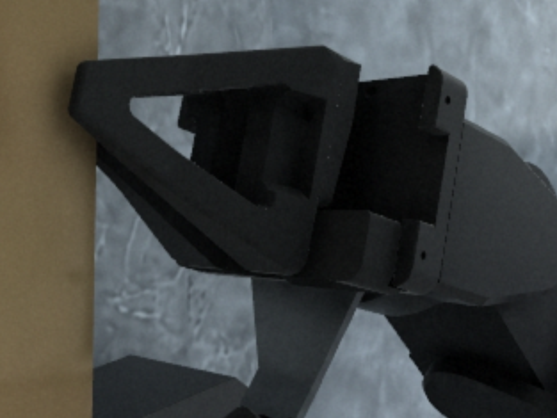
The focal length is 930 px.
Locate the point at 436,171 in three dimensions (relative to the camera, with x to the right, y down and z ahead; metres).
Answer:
(0.045, -0.011, 0.271)

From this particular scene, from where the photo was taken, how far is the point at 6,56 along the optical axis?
0.222m

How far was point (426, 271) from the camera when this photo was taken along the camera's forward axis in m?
0.264

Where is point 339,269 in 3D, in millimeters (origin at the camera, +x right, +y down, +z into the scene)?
(16, 17, 258)

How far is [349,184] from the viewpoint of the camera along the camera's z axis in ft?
0.956

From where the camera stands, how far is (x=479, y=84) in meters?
1.975

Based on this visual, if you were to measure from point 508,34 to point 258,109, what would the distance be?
1.878 meters

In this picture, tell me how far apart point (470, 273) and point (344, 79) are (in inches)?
3.05

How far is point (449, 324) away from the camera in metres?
0.357

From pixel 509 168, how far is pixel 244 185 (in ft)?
0.330

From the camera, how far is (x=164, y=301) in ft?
4.477

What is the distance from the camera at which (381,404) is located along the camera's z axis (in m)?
1.753

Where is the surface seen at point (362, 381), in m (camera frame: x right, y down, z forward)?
(0.151, 0.315, 1.709)

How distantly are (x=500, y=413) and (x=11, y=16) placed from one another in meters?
0.242

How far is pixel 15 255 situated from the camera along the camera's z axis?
0.225 metres

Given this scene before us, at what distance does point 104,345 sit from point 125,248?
0.465 feet

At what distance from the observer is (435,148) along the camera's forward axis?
10.74 inches
